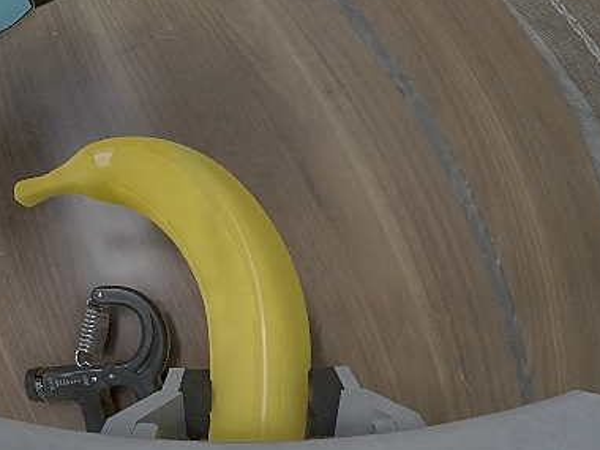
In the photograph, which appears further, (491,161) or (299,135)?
(491,161)

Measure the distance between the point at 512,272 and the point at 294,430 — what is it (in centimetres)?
26.8

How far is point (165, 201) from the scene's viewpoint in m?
0.117

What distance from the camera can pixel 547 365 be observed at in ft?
0.916

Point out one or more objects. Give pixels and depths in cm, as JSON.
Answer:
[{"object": "black hand grip exerciser", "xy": [67, 386], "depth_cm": 16.2}, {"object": "yellow toy banana", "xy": [193, 195], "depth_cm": 11.5}]

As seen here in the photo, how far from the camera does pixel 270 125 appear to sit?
0.807 feet

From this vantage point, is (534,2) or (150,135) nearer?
(150,135)

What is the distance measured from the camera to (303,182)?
24.4 centimetres

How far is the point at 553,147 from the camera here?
12.99 inches

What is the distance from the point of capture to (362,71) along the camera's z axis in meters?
0.276

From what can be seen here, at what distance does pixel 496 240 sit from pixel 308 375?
245mm

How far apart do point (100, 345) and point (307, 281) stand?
137mm

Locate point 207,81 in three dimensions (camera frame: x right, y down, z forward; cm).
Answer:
(-6.3, -10.6, 24.1)

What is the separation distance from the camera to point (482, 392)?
25.4 centimetres

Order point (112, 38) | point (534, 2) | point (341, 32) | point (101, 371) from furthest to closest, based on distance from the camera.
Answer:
1. point (534, 2)
2. point (341, 32)
3. point (112, 38)
4. point (101, 371)

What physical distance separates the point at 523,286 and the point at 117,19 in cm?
41.3

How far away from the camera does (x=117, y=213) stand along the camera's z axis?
0.209m

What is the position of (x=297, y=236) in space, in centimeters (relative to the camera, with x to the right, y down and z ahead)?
(-0.2, 0.7, 23.6)
